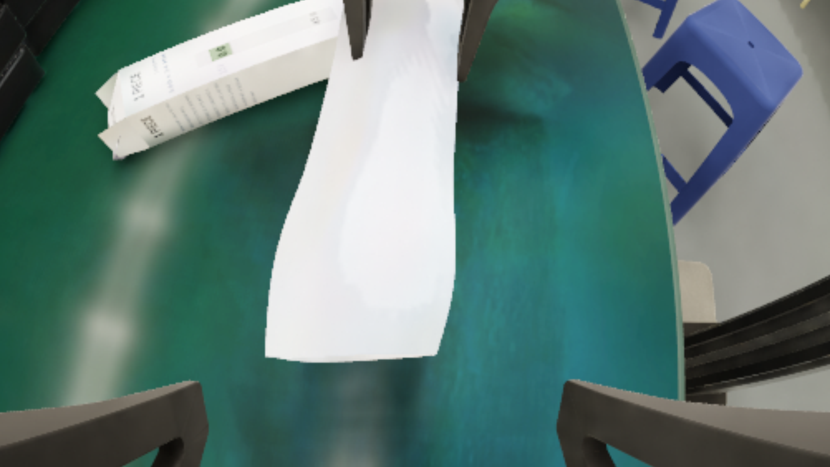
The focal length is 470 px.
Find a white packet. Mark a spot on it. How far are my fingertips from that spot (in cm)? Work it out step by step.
Where the fingertips would meet: at (383, 415), depth ≈ 9.6 cm
White packet: at (393, 211), depth ≈ 14.4 cm
Forward = object depth − fingertip depth = 14.4 − 9.6 = 4.8 cm
Right of the fingertips ≈ 0.4 cm
Down from the fingertips ≈ -4.3 cm
Distance = √(forward² + right² + down²) = √(4.8² + 0.4² + (-4.3)²) = 6.5 cm
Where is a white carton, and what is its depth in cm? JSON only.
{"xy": [149, 120], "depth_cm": 26.0}
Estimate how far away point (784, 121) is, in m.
1.24
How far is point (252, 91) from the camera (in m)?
0.28
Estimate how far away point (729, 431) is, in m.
0.04
